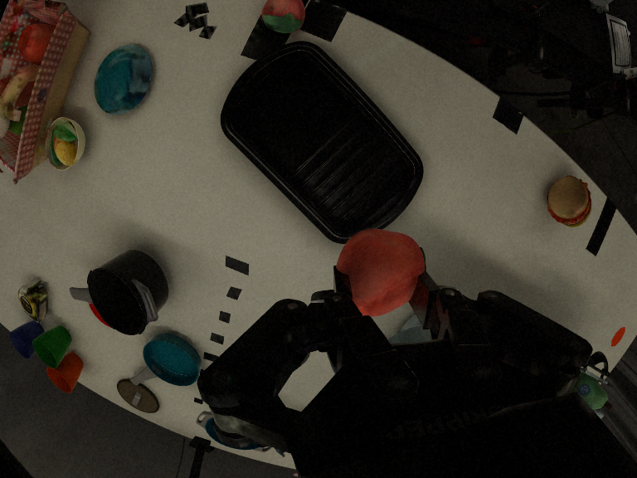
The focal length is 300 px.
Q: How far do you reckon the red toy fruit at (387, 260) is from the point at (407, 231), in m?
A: 0.280 m
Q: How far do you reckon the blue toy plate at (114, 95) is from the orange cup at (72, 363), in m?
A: 0.570 m
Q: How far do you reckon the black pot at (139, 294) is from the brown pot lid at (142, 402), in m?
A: 0.387 m
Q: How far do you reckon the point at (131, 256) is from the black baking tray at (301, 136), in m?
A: 0.290 m
